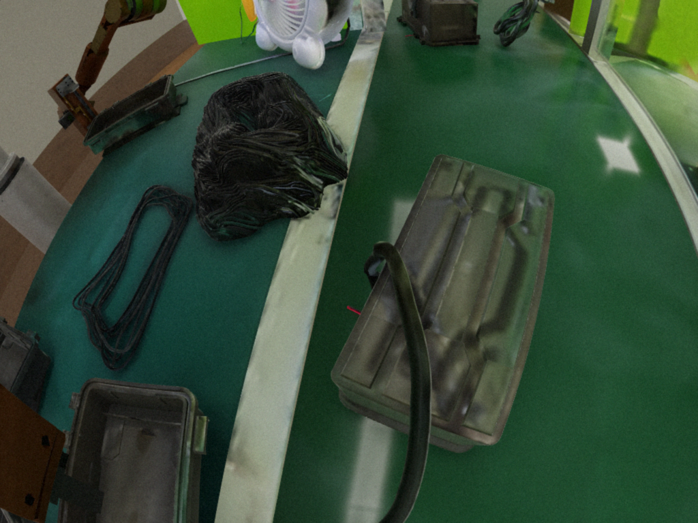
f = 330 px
Estimate the depth separation of the white desk fan seen at <298, 30> relative to the surface at <112, 462>. 23.3 centimeters.
dist the surface at <604, 368> to the white desk fan seen at <298, 30>? 54.3 centimeters.
From where this photo was taken, how far away is the surface at <604, 368>? 19.2 centimeters.
What distance separates the surface at <332, 477> from the camera? 18.8 centimeters.
Give me the depth of the surface at <319, 200>. 29.3 centimeters.
need distance the surface at <320, 432> to the surface at <412, 486> 11.8 centimeters.
